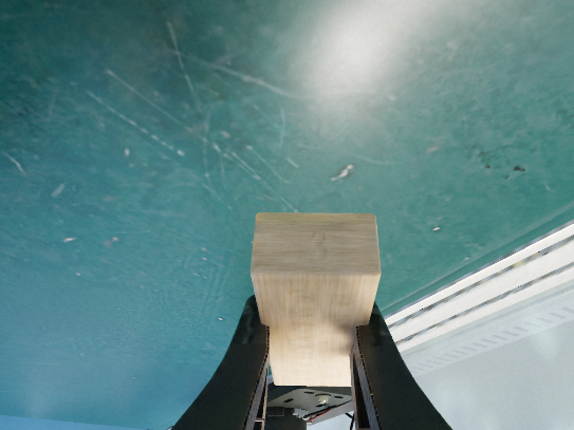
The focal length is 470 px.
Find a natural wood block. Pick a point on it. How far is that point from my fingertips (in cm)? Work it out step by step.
Where the fingertips would meet: pixel (313, 307), depth ≈ 12.5 cm
Natural wood block: pixel (331, 280), depth ≈ 8.9 cm
Ahead = object depth - fingertip depth = 8.9 - 12.5 = -3.6 cm
Right of the fingertips ≈ 0.3 cm
Down from the fingertips ≈ -1.5 cm
Straight-line distance = sqrt(ahead^2 + right^2 + down^2) = sqrt((-3.6)^2 + 0.3^2 + (-1.5)^2) = 3.9 cm
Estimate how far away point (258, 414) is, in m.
0.109
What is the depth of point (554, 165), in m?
0.222
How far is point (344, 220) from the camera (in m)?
0.095
